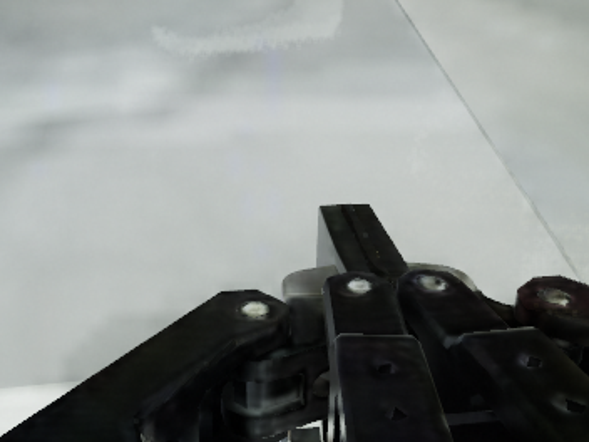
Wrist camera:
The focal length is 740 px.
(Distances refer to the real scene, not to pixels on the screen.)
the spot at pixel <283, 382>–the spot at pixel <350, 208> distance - 0.054 metres
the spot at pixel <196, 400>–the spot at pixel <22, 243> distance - 0.130 metres
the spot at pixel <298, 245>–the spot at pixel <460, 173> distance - 0.060 metres
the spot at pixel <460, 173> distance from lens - 0.234 metres
